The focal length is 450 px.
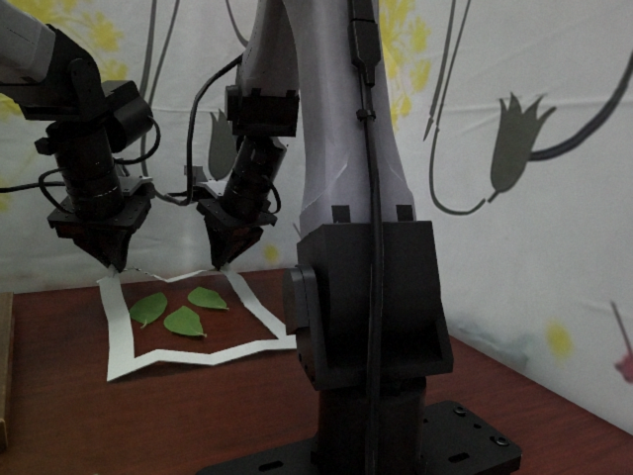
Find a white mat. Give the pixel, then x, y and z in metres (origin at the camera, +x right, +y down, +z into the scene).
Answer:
(122,321), at (-0.226, 0.097, 0.527)

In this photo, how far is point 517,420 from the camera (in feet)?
1.221

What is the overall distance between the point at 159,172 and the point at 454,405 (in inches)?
21.28

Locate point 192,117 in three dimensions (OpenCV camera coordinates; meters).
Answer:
(-0.129, -0.125, 0.470)

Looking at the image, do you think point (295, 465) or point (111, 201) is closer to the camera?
point (295, 465)

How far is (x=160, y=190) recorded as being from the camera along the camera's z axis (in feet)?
2.283

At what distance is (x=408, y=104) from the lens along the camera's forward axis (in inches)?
24.20

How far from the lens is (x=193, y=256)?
2.394 ft

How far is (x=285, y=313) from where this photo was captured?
0.270 metres

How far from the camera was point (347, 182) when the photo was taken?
25.6 centimetres

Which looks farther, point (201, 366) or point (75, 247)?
point (75, 247)

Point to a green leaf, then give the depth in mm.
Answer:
[145, 311], 577 mm

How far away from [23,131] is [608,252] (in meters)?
0.694

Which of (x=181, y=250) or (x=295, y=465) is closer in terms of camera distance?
(x=295, y=465)

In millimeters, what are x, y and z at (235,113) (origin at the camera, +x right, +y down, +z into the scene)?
(-96, -147, 537)

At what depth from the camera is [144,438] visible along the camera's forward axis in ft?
1.096

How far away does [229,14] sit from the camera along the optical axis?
2.299 feet

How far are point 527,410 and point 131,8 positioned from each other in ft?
2.295

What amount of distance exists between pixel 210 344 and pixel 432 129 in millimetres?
373
